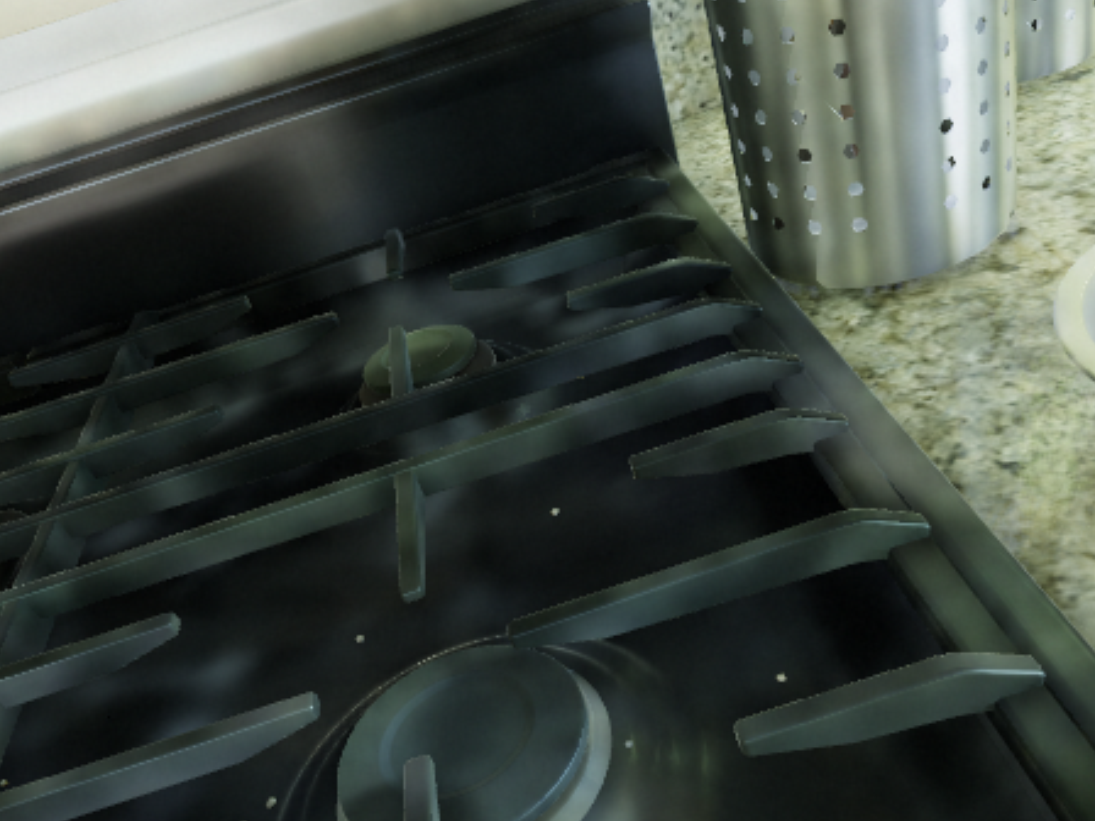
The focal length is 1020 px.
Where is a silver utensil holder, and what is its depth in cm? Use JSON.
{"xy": [908, 28], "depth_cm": 36.3}
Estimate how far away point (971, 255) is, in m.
0.43
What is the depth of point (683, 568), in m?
0.27
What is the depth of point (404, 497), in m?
0.34
